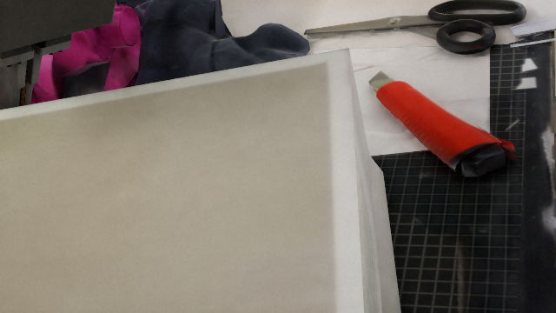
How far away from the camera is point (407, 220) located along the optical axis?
515 millimetres

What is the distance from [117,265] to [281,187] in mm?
92

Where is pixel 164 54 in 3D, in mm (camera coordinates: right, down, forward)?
(-103, -93, 698)

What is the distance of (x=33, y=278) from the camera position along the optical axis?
38.8 centimetres

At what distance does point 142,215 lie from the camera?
40.9 cm

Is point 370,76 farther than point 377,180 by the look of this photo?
Yes

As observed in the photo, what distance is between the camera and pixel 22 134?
0.507 meters

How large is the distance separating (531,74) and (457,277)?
22.6cm

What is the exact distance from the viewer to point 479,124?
57.9cm

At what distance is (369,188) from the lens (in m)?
0.495

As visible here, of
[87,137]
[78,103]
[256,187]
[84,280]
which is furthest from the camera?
[78,103]

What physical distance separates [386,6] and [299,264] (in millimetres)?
464

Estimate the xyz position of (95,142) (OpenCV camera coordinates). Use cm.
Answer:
(-11.4, -0.9, 47.9)

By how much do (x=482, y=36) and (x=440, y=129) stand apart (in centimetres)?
14.2

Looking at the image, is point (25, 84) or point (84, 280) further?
point (25, 84)

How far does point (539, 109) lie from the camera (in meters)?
0.579

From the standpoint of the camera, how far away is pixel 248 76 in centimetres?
50.0

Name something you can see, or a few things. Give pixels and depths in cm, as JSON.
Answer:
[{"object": "red utility cutter", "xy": [461, 156], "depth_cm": 52.8}, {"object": "scissors", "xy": [480, 24], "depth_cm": 67.3}]
